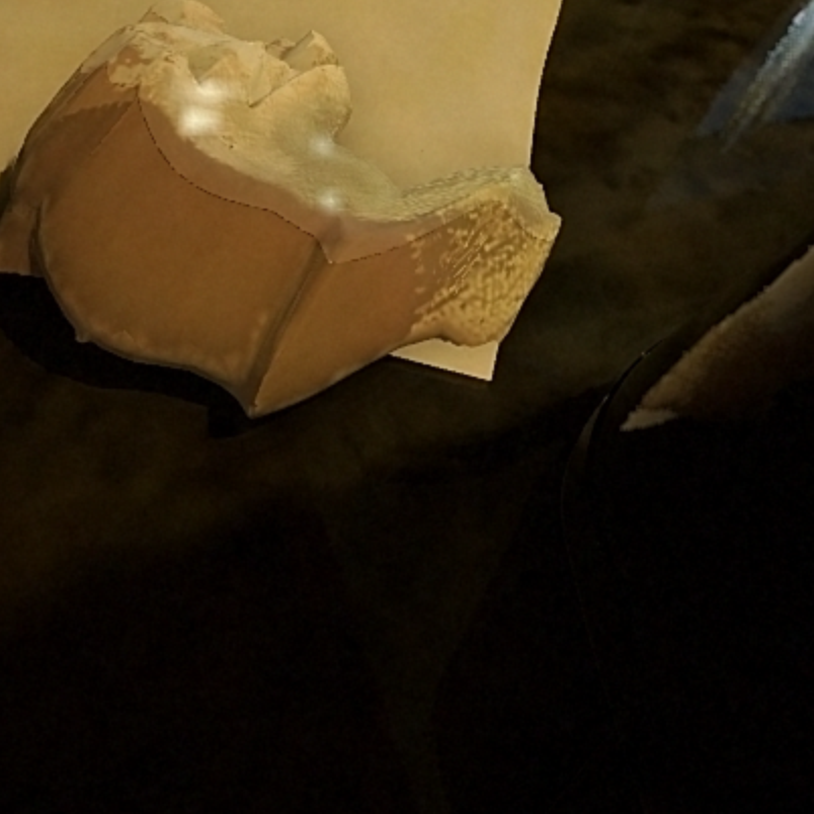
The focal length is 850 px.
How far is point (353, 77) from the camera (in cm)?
21.3
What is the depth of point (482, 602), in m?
0.146
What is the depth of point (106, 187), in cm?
15.2
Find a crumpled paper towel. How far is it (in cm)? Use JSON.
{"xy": [82, 179], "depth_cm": 15.3}
